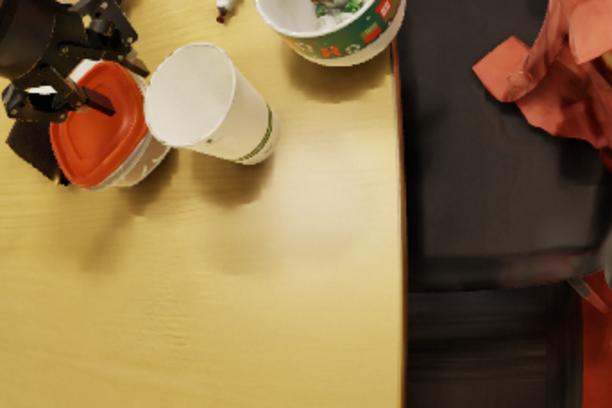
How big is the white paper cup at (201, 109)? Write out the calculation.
Physical size ≈ 12.1 cm
Edges: (162, 62), (247, 164)
Size in the image = √((247 − 162)² + (164 − 62)²) = 133 px
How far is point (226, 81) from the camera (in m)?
0.492
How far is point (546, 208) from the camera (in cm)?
60.5
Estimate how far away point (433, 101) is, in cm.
72.8
